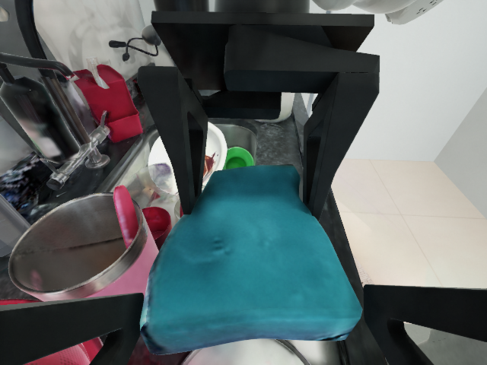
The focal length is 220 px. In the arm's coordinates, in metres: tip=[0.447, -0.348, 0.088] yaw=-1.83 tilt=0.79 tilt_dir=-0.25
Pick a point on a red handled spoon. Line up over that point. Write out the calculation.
Red handled spoon: pixel (129, 230)
Going straight down, the gripper lands at: (253, 314)
Error right in the image ≈ -0.105 m
Error up in the image ≈ 0.084 m
Image right, in the arm's axes = (cos(yaw), sin(yaw)) = (cos(-1.83), sin(-1.83)) = (-0.256, -0.967)
Image up, in the arm's axes = (-sin(yaw), cos(yaw)) = (0.967, -0.256)
Move = error right · image right + error up · image up = -0.105 · (-0.256, -0.967) + 0.084 · (0.967, -0.256) = (0.108, 0.080) m
New position = tip + move = (0.447, -0.348) + (0.108, 0.080) = (0.555, -0.268) m
Distance to move = √(0.108² + 0.080²) = 0.134 m
Lined up before the move (within 0.02 m)? 0.134 ≥ 0.02, so no
